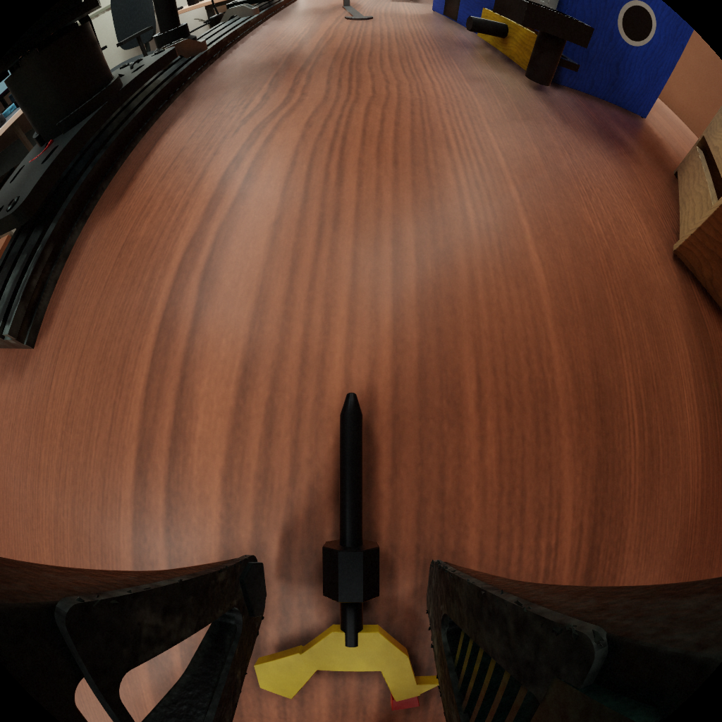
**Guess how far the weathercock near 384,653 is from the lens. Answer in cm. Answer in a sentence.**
The depth of the weathercock near 384,653 is 6.0cm.

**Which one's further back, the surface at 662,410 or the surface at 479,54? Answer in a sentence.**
From the camera's viewpoint, the farther of the surface at 662,410 and the surface at 479,54 is the surface at 479,54.

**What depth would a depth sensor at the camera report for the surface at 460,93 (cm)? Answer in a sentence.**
The surface at 460,93 lies at roughly 16.3cm from the camera.

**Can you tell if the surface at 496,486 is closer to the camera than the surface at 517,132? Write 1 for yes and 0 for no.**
1

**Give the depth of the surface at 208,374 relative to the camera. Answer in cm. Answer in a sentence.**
The range from the camera to the surface at 208,374 is 9.6cm.

